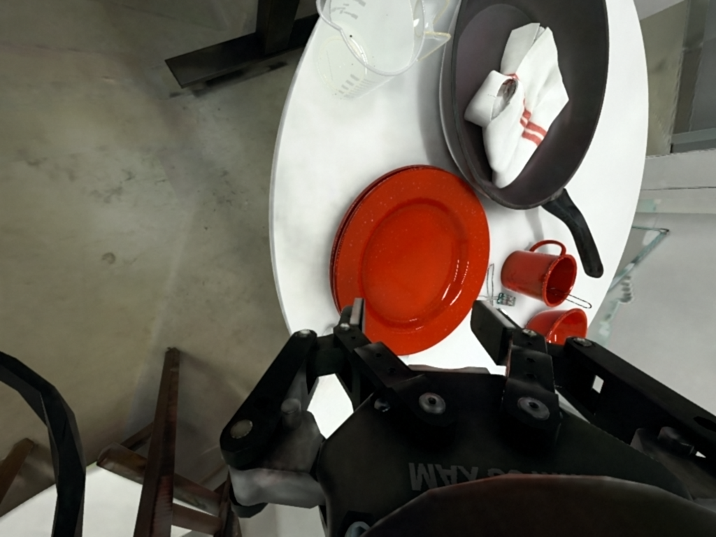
Please estimate how far the red mug near (544, 271) lies from the point at (277, 429). (in cm) Just the number.
45.3

20 cm: is the red mug near (544, 271) farther than that from the camera?
Yes

how far apart the white red striped towel near (517, 129) and the red plate near (437, 253)
(in cm) Just the number.
21.1

What's the z-distance of the point at (199, 24) from the camera (cm)? Just the number.
73.8

Would you say the point at (292, 498) is behind the point at (150, 533), depth-wise, from the camera's view?
No

Report the point-to-point distance between the point at (477, 303) and the point at (150, 533). (in cm) Just the number.
73.1

What's the distance from my viewpoint to the red plate near (437, 253) (cm)? Just the number.
36.3

